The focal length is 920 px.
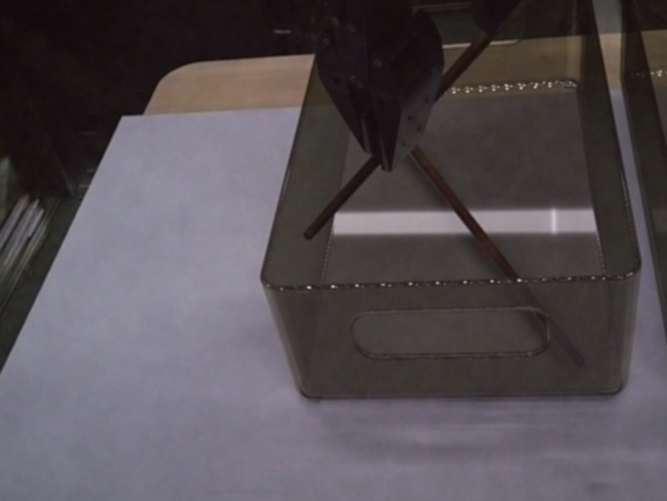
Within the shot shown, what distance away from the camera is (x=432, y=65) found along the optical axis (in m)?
0.389

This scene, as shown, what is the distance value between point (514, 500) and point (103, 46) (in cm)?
142.2

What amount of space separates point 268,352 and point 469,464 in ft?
0.392

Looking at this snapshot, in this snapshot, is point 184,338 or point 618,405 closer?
point 618,405

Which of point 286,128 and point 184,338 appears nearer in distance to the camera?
point 184,338

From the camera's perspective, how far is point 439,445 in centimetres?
40.5

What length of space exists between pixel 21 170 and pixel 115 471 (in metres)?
1.283

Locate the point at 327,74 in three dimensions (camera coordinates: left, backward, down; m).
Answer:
(0.002, -0.389, -0.075)

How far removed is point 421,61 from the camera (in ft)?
1.249

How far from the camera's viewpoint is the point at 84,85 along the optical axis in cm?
145.3

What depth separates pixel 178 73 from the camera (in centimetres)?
71.8

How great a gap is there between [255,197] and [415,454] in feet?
0.688

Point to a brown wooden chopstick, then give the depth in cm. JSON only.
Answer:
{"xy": [468, 221], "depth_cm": 49.4}

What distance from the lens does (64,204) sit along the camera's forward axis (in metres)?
1.654

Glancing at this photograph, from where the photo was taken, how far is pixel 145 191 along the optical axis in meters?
0.574

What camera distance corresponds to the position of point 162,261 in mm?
524

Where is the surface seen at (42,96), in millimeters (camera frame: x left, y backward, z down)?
(476, -1516, -251)

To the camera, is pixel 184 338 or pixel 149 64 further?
pixel 149 64
